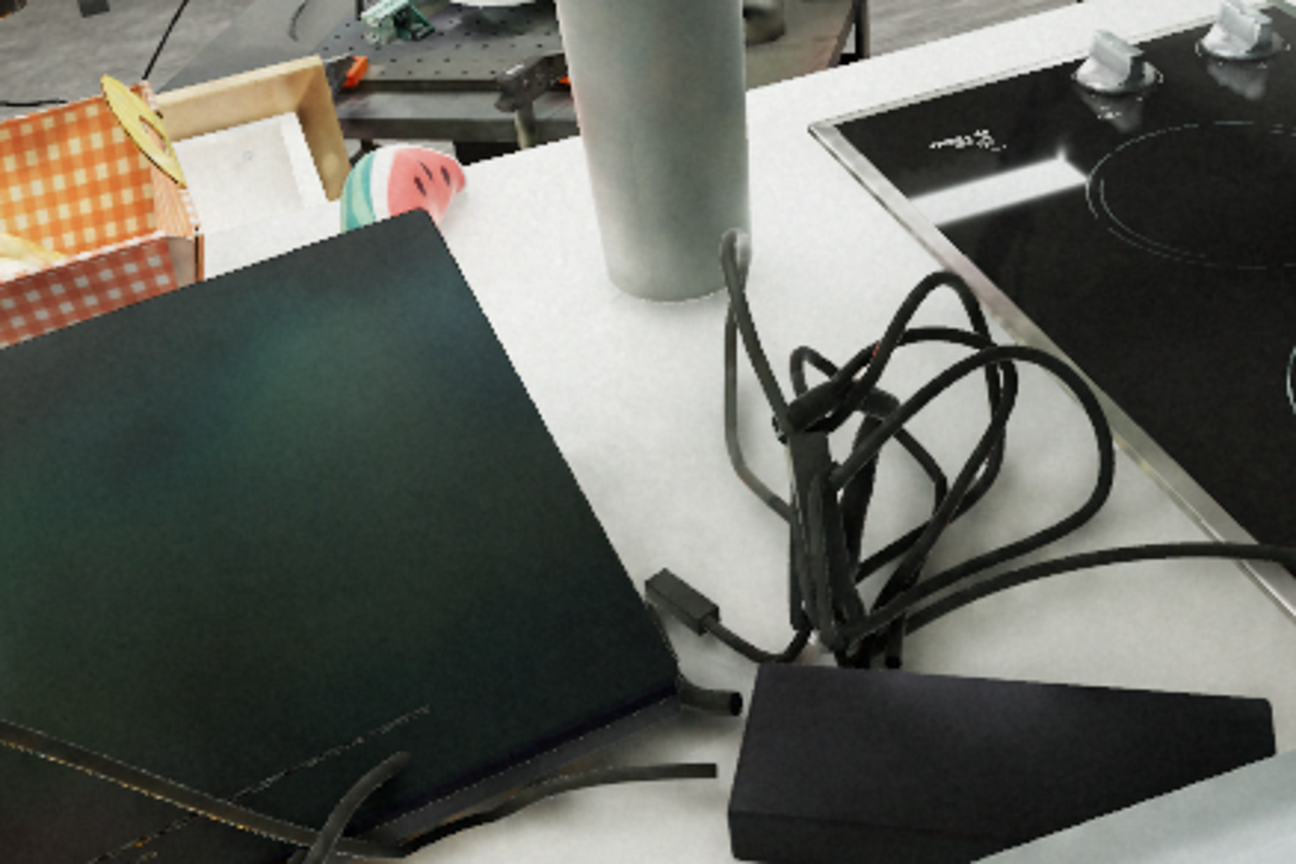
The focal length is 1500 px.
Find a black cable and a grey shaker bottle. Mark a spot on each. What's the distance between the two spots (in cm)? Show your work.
Black cable: pixel (818, 566), depth ≈ 50.8 cm
Grey shaker bottle: pixel (664, 164), depth ≈ 67.8 cm
Offset in the image plane ≈ 18.5 cm
Depth offset = 67.8 - 50.8 = 17.0 cm
Distance = √(offset in the image plane² + depth offset²) = √(18.5² + 17.0²) = 25.1 cm
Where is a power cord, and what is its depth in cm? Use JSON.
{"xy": [877, 365], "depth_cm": 54.7}
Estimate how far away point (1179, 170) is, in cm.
75.7
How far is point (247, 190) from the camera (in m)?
1.136
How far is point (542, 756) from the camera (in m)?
0.508
